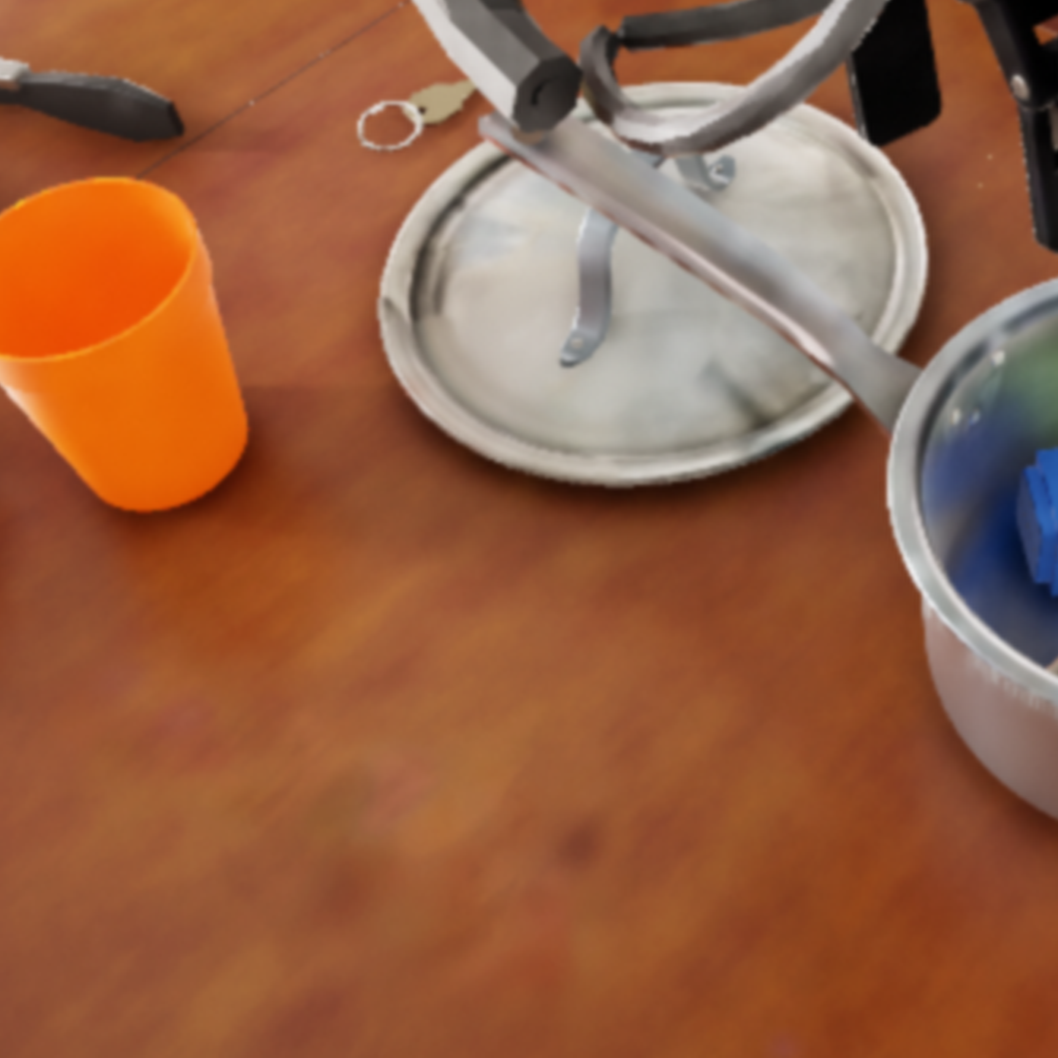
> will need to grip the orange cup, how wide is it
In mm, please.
75
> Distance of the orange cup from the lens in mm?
546
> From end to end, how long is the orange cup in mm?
109
